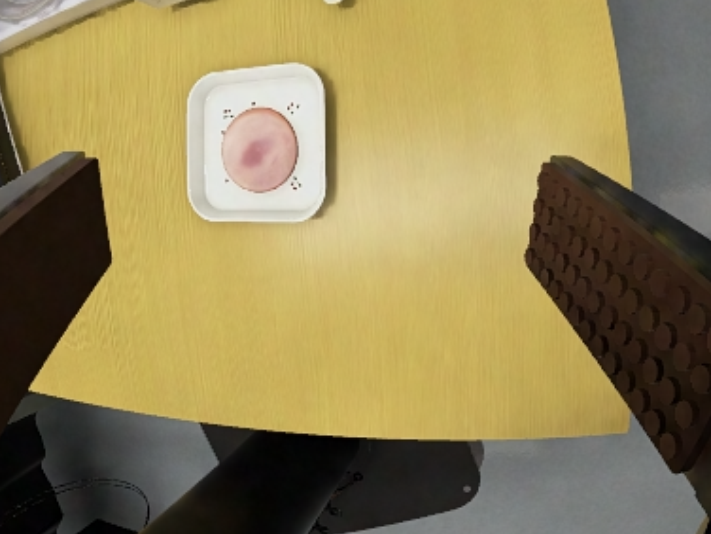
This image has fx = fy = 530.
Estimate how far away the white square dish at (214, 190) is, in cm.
52.0
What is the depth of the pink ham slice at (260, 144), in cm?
52.4
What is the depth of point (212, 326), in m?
0.557
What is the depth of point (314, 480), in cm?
65.8
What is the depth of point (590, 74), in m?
0.419
